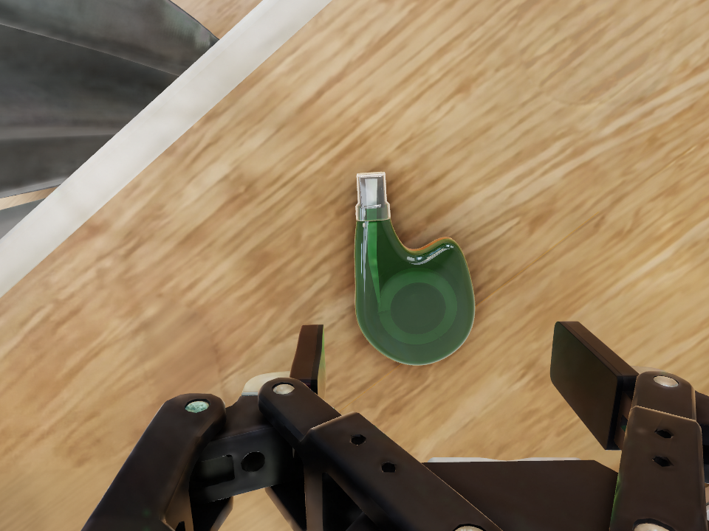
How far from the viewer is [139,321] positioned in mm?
224

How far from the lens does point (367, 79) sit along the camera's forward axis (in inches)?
7.77

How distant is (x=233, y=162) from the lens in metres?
0.205

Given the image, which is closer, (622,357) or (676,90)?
(676,90)

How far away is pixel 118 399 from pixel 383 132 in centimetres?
17.3

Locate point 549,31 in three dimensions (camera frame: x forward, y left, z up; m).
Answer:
(0.194, -0.076, 0.092)

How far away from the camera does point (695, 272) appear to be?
224mm

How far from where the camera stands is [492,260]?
0.722 feet

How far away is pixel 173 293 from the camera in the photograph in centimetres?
22.0

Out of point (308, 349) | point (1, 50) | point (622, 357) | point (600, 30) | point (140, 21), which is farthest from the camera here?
point (140, 21)

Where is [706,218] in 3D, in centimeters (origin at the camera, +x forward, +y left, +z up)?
(21.7, -15.3, 2.0)

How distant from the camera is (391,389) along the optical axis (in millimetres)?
237

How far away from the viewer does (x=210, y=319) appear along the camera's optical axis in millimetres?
224

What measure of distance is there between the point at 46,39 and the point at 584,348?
0.460 metres

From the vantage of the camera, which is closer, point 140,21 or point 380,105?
point 380,105

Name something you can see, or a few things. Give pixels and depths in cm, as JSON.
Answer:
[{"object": "green tape dispenser", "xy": [410, 305], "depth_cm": 20.6}]

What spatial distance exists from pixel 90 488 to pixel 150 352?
8.2 cm

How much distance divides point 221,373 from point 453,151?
0.144 metres
